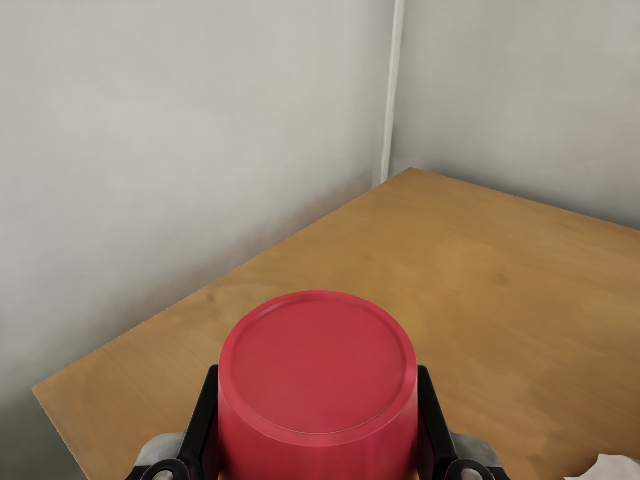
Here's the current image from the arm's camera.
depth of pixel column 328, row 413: 3.9 inches
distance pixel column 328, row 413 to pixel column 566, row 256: 14.1 inches
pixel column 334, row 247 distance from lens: 15.2 inches
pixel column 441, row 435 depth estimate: 4.4 inches
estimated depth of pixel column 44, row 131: 11.1 inches
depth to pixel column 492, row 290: 13.0 inches
